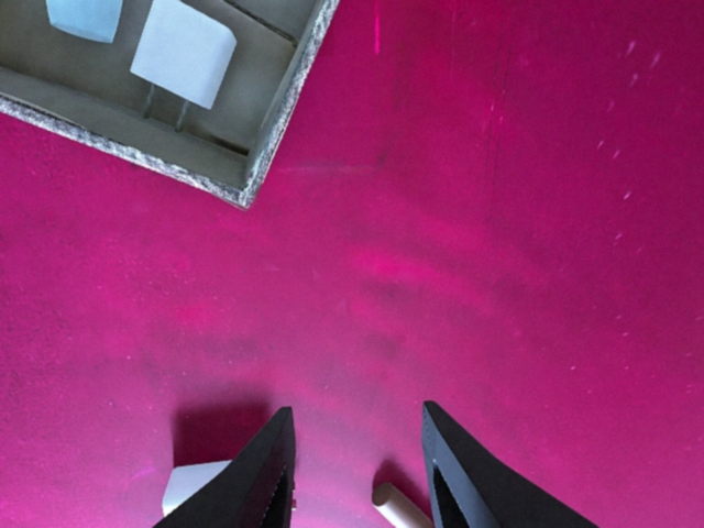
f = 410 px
For the small white charger cube located at [180, 36] versus the brown cylinder tube located at [396, 512], closer to the camera is the small white charger cube.
Seen from the camera, pixel [178, 164] lies at a depth of 0.124 m.
The distance from the camera to pixel [484, 526] is 0.064 m.
Of pixel [250, 124] and pixel [501, 504], the camera is closer to pixel [501, 504].
Relative to the camera, pixel [116, 26] sits at a depth of 0.150 m.
From the look of it, pixel [224, 83] is 0.167 m from the camera.
The actual distance between pixel [116, 26] and the brown cylinder tube located at [396, 512] is close to 0.270 m.
The actual distance between the small white charger cube located at [180, 36] and pixel [178, 164] is close to 0.054 m.
